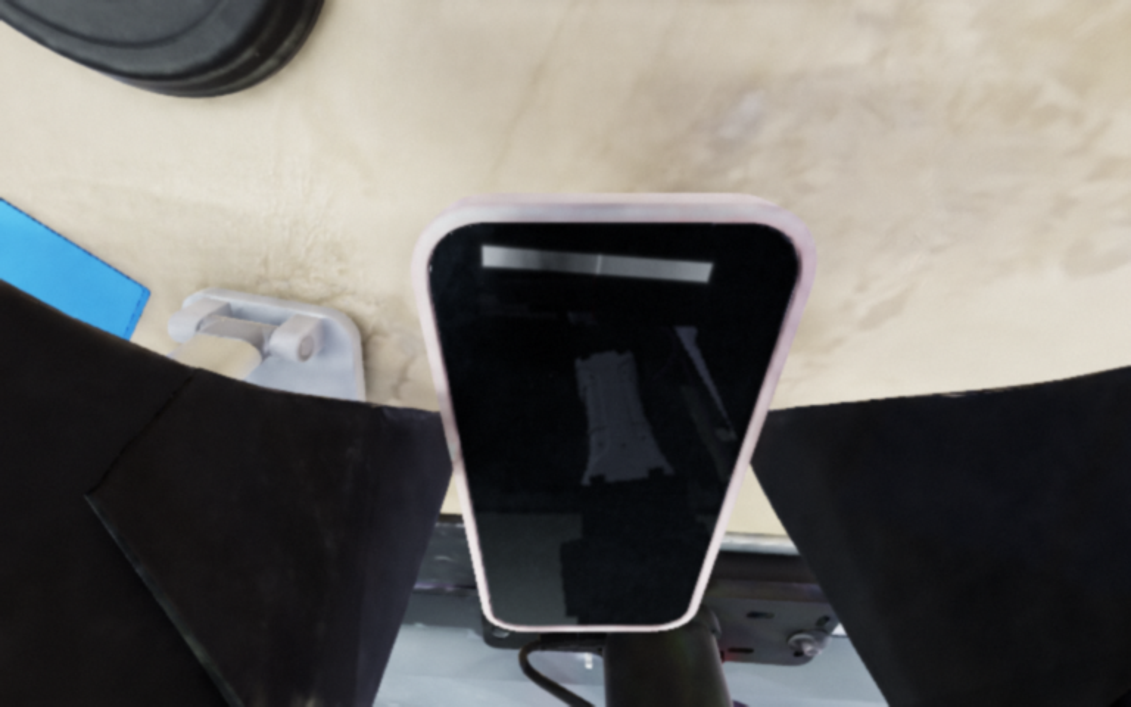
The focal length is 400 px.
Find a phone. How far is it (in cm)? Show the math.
Pixel: (651, 377)
Opposite edges: (440, 412), (767, 412)
Size in the image = 767 - 440 = 327 px
Physical size ≈ 7.4 cm
Distance = focal length * physical size / size in the image = 400 * 7.4 / 327 = 9.1 cm
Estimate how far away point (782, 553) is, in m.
0.235
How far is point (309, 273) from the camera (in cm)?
15.7
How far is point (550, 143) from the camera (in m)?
0.132
